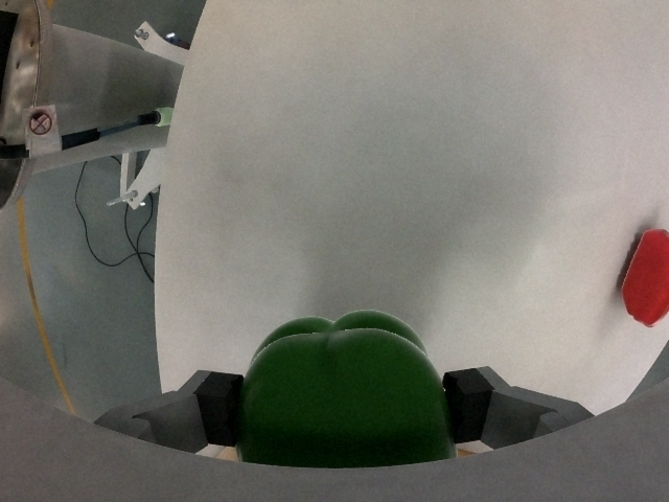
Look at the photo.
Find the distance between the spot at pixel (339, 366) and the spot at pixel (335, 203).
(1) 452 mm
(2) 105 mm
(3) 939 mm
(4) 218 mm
(2)
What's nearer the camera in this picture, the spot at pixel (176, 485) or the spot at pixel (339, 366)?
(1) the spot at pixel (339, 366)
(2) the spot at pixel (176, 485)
(2)
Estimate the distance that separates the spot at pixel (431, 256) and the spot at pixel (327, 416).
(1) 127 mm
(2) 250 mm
(1)
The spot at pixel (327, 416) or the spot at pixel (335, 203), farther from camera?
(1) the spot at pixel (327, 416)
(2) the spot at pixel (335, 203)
(2)
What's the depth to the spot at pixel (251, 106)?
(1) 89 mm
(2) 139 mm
(2)
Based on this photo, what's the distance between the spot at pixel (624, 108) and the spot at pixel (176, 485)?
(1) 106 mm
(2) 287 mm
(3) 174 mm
(2)
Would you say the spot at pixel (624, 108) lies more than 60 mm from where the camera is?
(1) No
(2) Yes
(2)
